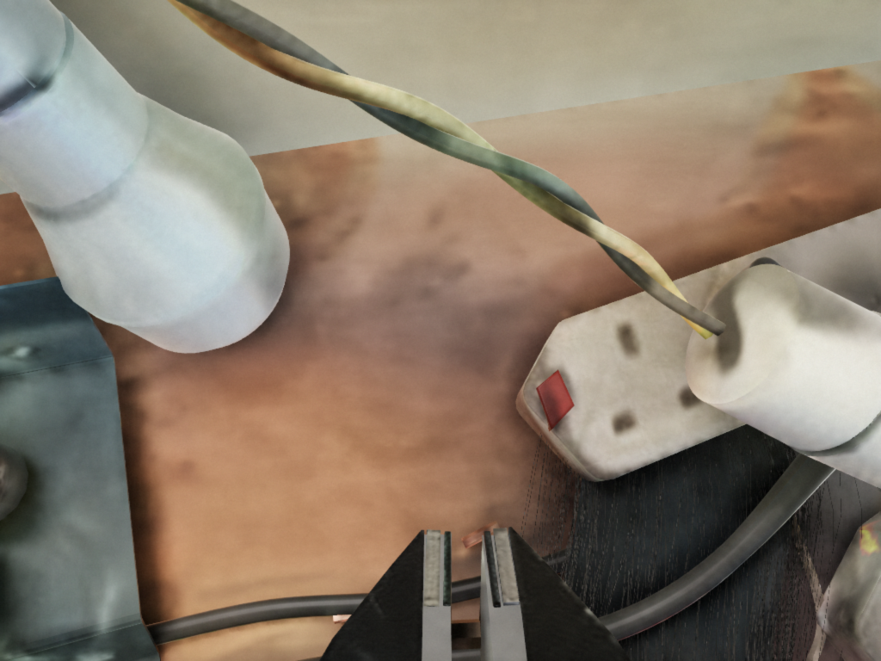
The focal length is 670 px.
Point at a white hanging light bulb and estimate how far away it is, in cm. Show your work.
Position in the image: (212, 270)
Endpoints: (53, 266), (171, 109)
Span in the image = √((171 − 53)² + (266 − 109)²) = 196 px
Real span ≈ 5.0 cm
Depth = focal length × real span ÷ span in the image = 670 × 5.0 ÷ 196 = 17.1 cm
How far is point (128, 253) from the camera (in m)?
0.163
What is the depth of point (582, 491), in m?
0.207
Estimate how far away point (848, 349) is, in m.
0.125
